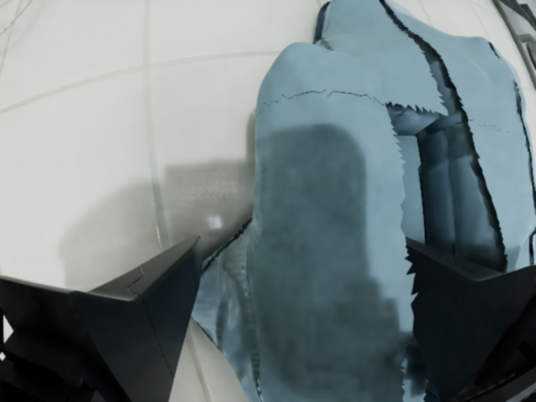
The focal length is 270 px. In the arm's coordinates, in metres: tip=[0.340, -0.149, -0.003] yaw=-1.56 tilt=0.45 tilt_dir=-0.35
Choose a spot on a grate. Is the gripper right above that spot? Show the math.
Grate: pixel (524, 56)
Spot straight below the gripper: (282, 243)
Offset right in the image ≈ 0.377 m
Offset up in the image ≈ 0.229 m
Image right, in the arm's axes = (cos(yaw), sin(yaw)) = (cos(-1.56), sin(-1.56)) = (0.011, -1.000)
Image up, in the arm's axes = (-sin(yaw), cos(yaw)) = (1.000, 0.011)
Move = offset right * image right + offset up * image up = 0.377 * (0.011, -1.000) + 0.229 * (1.000, 0.011) = (0.233, -0.374) m
Goal = tip + move = (0.340, -0.149) + (0.233, -0.374) = (0.573, -0.523) m
Distance to move = sqrt(0.233^2 + (-0.374)^2) = 0.441 m
Lined up (within 0.02 m)? 0.441 >= 0.02, so no
